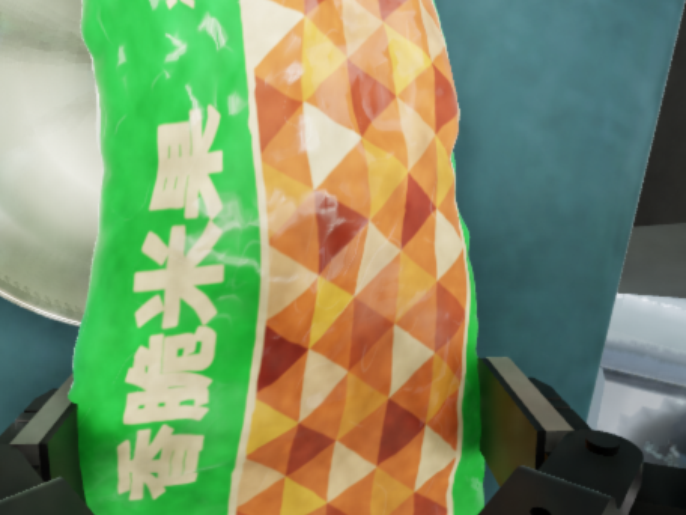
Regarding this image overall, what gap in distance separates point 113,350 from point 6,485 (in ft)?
0.097

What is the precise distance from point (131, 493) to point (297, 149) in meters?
0.076

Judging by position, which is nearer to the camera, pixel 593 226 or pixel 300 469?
pixel 300 469

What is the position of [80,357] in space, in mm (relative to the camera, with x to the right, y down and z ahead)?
(-52, 20, 117)

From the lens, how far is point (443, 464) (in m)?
0.139

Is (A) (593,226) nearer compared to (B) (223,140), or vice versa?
(B) (223,140)

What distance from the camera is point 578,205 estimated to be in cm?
19.6

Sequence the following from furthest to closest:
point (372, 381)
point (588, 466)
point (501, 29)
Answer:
point (501, 29) → point (372, 381) → point (588, 466)

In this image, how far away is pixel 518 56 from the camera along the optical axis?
0.191 metres

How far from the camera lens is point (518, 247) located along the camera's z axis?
0.624ft

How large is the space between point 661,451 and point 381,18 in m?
0.345

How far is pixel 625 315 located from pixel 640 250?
1.197ft

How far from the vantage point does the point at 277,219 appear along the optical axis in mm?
111

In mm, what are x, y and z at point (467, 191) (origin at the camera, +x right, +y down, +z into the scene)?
(38, -20, 186)

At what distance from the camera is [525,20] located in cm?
19.2

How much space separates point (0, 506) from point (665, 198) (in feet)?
0.779

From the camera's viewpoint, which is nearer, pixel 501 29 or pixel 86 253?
pixel 86 253

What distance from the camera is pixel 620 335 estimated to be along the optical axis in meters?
0.616

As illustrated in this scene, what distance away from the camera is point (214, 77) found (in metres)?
0.111

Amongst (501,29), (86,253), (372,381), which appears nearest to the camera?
(372,381)

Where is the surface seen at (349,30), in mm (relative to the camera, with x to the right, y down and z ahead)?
(1, -46, 120)

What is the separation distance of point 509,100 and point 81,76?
127 millimetres

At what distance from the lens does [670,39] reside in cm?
20.6
